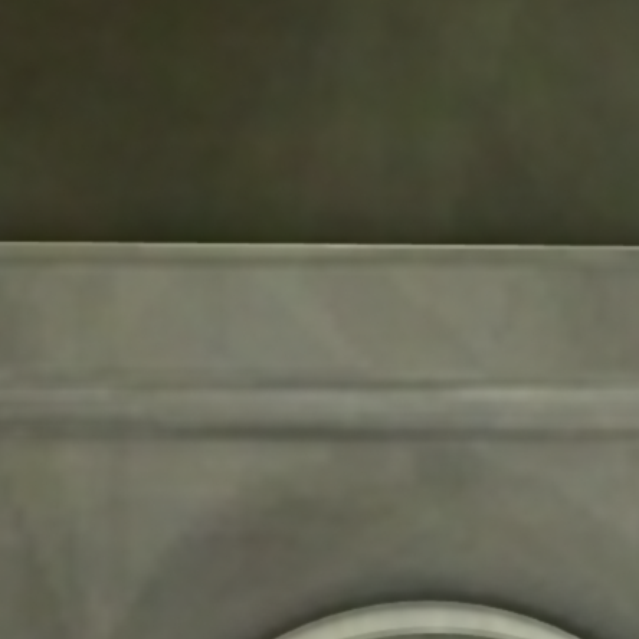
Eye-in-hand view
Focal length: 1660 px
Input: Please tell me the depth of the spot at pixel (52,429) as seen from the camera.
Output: Maybe 0.131 m.
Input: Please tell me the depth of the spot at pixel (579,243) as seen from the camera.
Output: Maybe 0.178 m.
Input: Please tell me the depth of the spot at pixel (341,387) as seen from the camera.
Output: Maybe 0.128 m.
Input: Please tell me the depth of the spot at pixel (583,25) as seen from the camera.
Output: Maybe 0.179 m.
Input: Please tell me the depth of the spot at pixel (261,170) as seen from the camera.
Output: Maybe 0.179 m.
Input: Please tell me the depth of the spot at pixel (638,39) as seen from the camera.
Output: Maybe 0.179 m.
